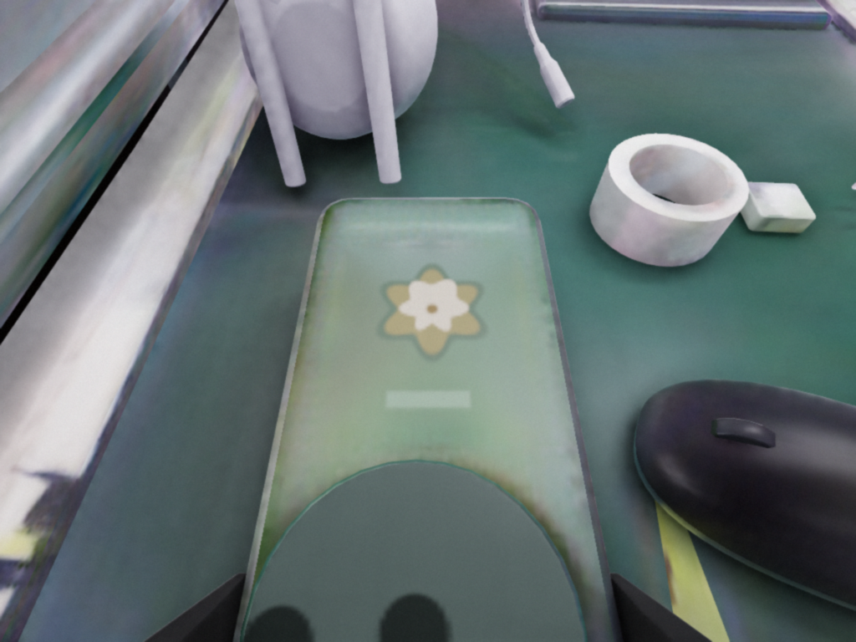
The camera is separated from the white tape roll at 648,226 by 18 cm.
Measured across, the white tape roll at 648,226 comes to 5 cm.
